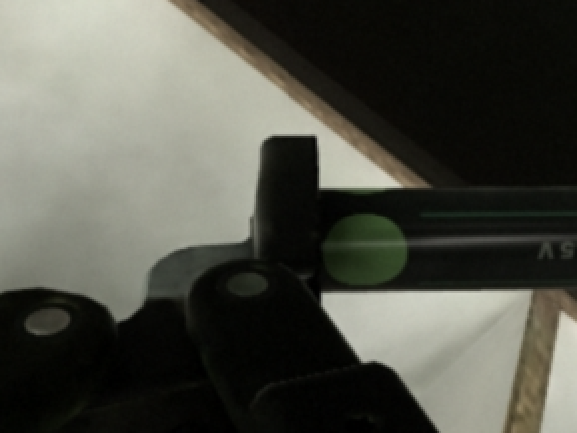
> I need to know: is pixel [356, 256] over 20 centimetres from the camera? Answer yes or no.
No
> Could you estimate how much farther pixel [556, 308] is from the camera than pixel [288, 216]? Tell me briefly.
Approximately 27.4 centimetres.
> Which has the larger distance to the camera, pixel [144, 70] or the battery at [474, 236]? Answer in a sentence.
Pixel [144, 70] sits farther back.
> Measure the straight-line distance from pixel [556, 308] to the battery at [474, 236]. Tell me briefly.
Roughly 26.4 centimetres.
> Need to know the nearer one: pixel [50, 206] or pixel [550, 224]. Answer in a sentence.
Pixel [550, 224] is nearer the lens.
